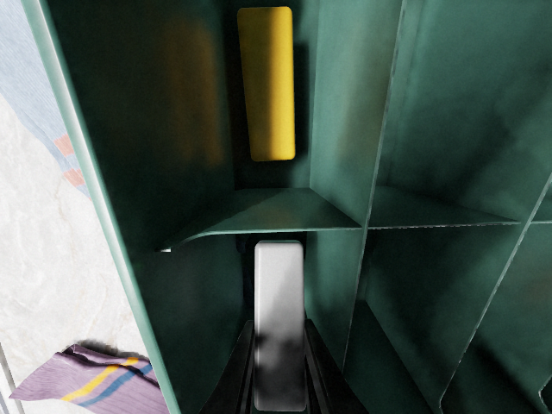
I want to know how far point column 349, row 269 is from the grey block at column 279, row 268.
around 31 mm
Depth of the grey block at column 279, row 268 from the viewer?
around 77 mm
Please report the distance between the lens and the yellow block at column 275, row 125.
around 85 mm
